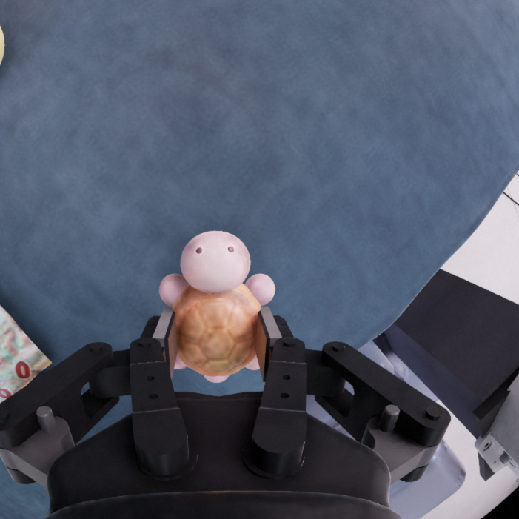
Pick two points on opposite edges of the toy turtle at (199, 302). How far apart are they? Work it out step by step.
Real span ≈ 4.9 cm
Edge pixels: (159, 295), (257, 314)
Apparent span = √((257 - 159)² + (314 - 295)²) = 100 px
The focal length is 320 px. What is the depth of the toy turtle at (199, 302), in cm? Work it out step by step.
Distance from the camera = focal length · real span / apparent span = 320 · 4.9 / 100 = 15.7 cm
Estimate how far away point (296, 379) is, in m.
0.087
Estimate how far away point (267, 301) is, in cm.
15.9
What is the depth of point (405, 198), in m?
0.199
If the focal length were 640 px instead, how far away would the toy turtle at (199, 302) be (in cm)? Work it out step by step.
Distance from the camera = focal length · real span / apparent span = 640 · 4.9 / 100 = 31.4 cm
